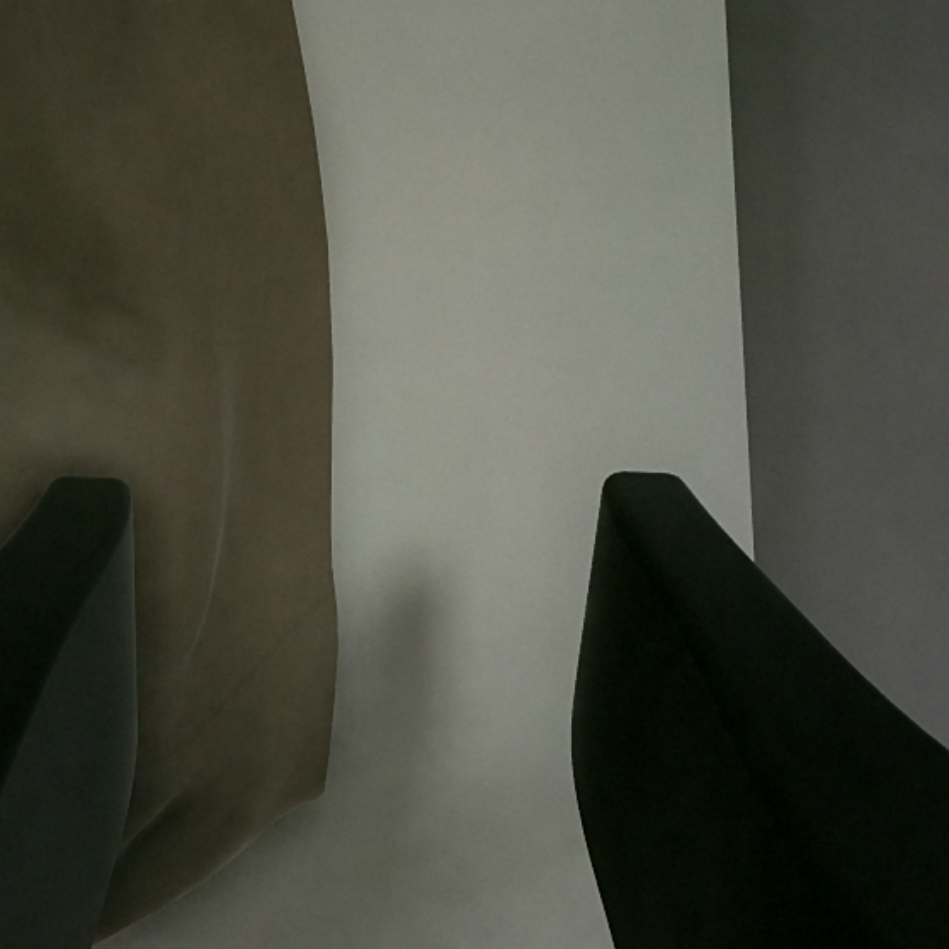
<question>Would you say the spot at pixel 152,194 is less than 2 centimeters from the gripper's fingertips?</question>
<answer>no</answer>
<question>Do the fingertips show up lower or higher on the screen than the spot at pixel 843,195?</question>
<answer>lower</answer>
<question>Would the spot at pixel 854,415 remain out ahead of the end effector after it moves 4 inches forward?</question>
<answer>no</answer>
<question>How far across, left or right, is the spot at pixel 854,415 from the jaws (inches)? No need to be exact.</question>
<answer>right by 2 inches</answer>
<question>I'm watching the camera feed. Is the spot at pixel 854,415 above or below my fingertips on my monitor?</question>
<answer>above</answer>
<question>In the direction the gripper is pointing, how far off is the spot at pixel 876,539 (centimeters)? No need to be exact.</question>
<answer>about 5 centimeters</answer>
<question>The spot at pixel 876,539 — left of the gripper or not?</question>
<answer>no</answer>
